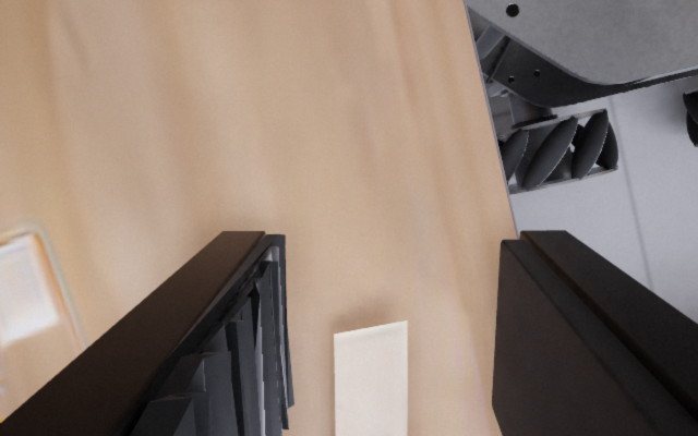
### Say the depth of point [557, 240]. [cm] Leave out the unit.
7.1

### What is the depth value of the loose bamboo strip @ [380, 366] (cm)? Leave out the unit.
9.4

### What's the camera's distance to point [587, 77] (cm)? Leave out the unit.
50.5

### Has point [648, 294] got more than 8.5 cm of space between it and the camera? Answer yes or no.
no

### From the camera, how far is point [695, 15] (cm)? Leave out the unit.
49.7

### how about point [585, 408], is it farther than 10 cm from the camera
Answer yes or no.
no

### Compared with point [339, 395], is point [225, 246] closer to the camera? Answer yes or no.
yes

